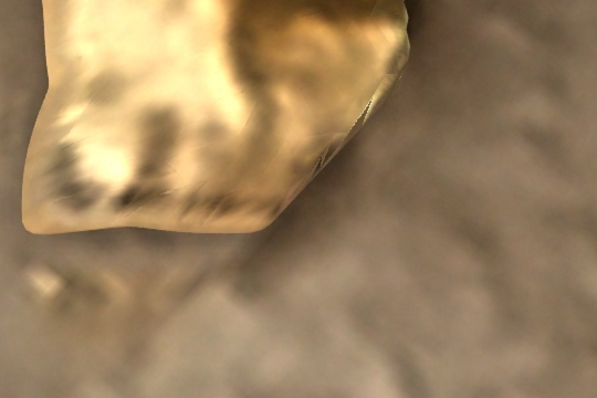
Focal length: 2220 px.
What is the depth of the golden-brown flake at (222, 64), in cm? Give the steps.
Physical size ≈ 5.0 cm
Endpoints: (46, 65), (406, 63)
Size in pixels = √((406 − 46)² + (65 − 63)²) = 360 px
Depth = focal length × physical size ÷ size in pixels = 2220 × 5.0 ÷ 360 = 30.8 cm
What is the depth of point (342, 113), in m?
0.287
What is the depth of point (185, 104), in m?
0.290
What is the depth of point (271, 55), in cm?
28.9
